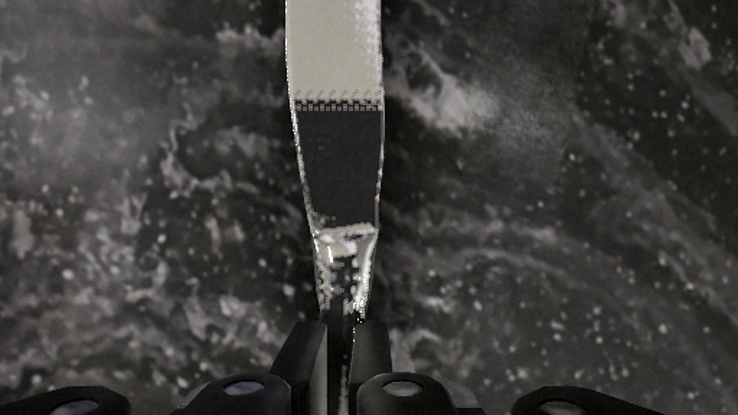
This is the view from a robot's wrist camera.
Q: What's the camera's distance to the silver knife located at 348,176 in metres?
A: approximately 0.106m
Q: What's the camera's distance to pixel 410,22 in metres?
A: approximately 0.121m
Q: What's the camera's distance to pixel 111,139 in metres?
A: approximately 0.121m
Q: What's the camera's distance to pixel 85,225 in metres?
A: approximately 0.121m
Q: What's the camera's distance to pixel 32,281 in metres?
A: approximately 0.122m
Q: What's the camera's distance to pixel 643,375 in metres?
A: approximately 0.125m
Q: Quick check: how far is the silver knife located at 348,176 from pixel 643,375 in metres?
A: approximately 0.089m
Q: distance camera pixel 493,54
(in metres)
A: approximately 0.122m
